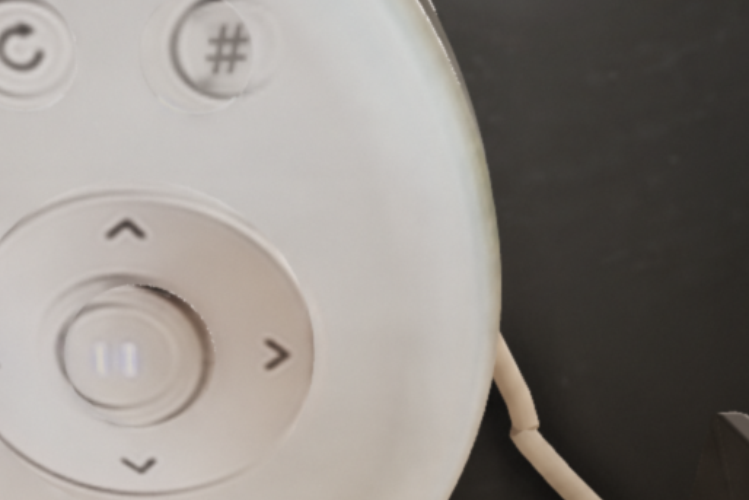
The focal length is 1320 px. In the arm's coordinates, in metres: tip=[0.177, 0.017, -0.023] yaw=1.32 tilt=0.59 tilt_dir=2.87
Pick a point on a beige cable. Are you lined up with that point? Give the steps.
Beige cable: pixel (510, 372)
Going straight down, the gripper lands at: (251, 435)
Offset right in the image: about 0.043 m
Offset up in the image: about 0.001 m
Image right, in the arm's axes = (cos(yaw), sin(yaw)) = (cos(1.32), sin(1.32)) = (0.248, 0.969)
Image up, in the arm's axes = (-sin(yaw), cos(yaw)) = (-0.969, 0.248)
Move = offset right * image right + offset up * image up = 0.043 * (0.248, 0.969) + 0.001 * (-0.969, 0.248) = (0.010, 0.042) m
Target = tip + move = (0.177, 0.017) + (0.010, 0.042) = (0.187, 0.059) m
Distance to move = sqrt(0.010^2 + 0.042^2) = 0.043 m
Lined up (within 0.02 m)? 0.043 >= 0.02, so no
